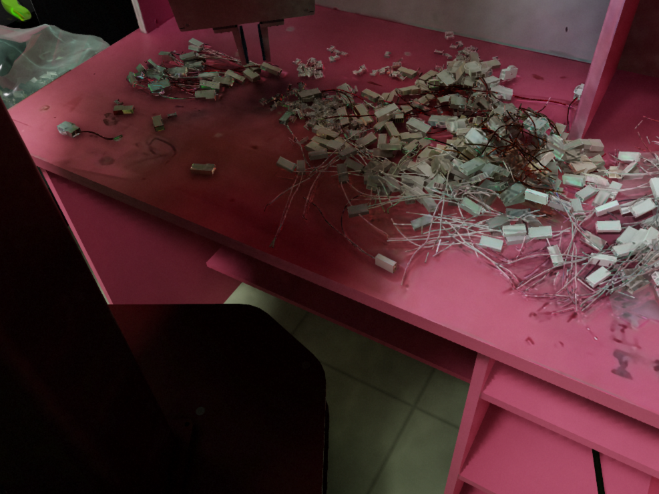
In this picture, how far from the camera is the spot at pixel (308,388)?
1. 208 centimetres 2. 81 centimetres 3. 130 centimetres
-> 2.
In this picture, how far from the camera is the spot at pixel (238,490)?
1. 50 centimetres 2. 72 centimetres
-> 2.
In this picture, how far from the camera is the spot at pixel (264,447)?
1. 53 centimetres 2. 75 centimetres 3. 37 centimetres 4. 26 centimetres
-> 2.
In this picture, how far from the camera is the spot at pixel (55,460)?
1. 111 centimetres 2. 51 centimetres
-> 2.
In this picture, how far from the camera is the spot at pixel (277,451)?
1. 37 centimetres 2. 75 centimetres
-> 2.
In this picture, how far from the camera is the spot at pixel (231,481)?
1. 327 centimetres 2. 72 centimetres 3. 34 centimetres 4. 154 centimetres
-> 2.
What is the distance between the spot at pixel (277,451) and the spot at pixel (605,241), measured point to point?
1. 82 centimetres 2. 26 centimetres 3. 15 centimetres 4. 47 centimetres
-> 4.
How far from the spot at pixel (264,447) is the spot at pixel (231,481)?
1. 6 centimetres 2. 11 centimetres
-> 1.
